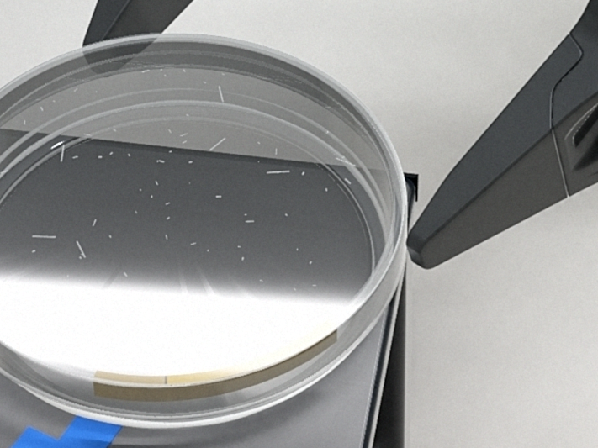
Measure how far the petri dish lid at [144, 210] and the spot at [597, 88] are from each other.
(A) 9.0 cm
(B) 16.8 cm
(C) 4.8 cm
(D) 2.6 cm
A
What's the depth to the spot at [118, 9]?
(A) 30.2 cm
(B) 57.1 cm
B
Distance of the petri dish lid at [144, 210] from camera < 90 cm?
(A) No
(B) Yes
B
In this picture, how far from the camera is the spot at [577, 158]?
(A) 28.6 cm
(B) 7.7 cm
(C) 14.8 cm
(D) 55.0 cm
D
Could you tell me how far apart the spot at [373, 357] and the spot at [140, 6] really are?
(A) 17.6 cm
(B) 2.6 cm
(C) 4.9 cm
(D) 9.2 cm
D
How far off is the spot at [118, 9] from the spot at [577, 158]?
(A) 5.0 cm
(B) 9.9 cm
B
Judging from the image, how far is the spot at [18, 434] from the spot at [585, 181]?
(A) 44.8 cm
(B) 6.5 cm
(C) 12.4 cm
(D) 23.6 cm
C
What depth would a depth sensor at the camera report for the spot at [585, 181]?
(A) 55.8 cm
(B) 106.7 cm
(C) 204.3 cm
A
